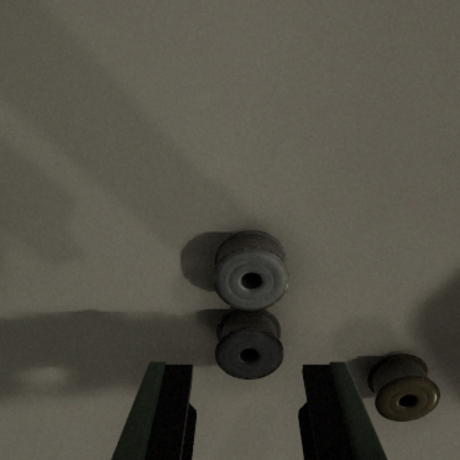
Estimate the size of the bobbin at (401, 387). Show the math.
Actual span ~ 2.4 cm
Opposite edges: (386, 357), (417, 419)
Span in the image = sqrt((417 - 386)**2 + (419 - 357)**2) = 69 px
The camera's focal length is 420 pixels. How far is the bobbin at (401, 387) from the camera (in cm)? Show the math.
Depth = focal length * actual span / span in the image = 420 * 2.4 / 69 = 14.6 cm
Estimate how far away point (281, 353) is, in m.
0.132
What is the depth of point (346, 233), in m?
0.126
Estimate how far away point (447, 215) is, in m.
0.123
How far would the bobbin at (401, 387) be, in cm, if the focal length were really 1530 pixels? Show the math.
Depth = focal length * actual span / span in the image = 1530 * 2.4 / 69 = 53.2 cm
